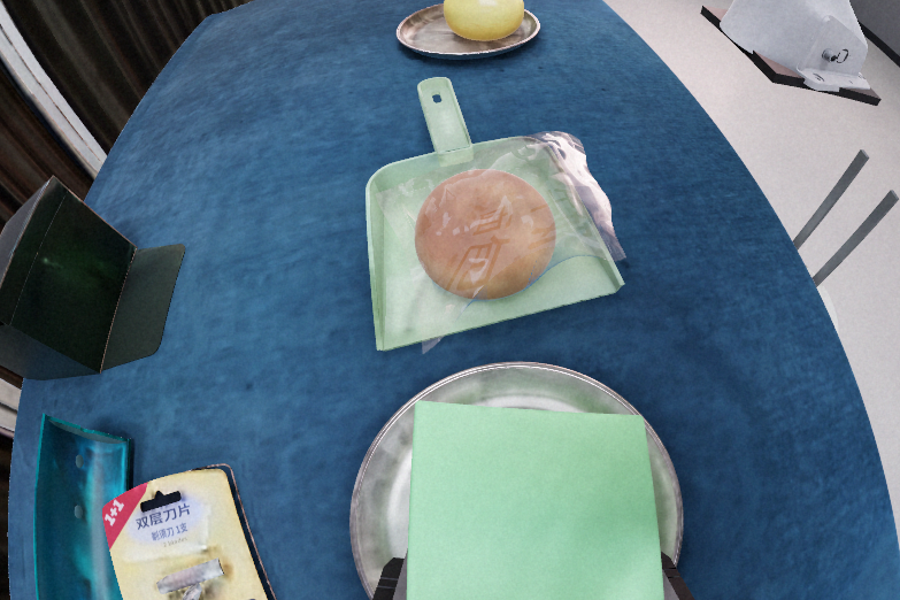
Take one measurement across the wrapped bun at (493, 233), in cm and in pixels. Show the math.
Physical size: about 9.8 cm
Edge pixels: (409, 269), (601, 189)
Apparent size = sqrt((601 - 409)^2 + (269 - 189)^2) = 208 px
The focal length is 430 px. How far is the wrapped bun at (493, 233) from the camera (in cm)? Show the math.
Distance = focal length * physical size / apparent size = 430 * 9.8 / 208 = 20.3 cm
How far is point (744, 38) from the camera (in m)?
0.342
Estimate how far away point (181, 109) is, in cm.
34.1
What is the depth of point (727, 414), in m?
0.189
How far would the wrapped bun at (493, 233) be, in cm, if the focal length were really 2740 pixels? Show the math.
Distance = focal length * physical size / apparent size = 2740 * 9.8 / 208 = 129.1 cm
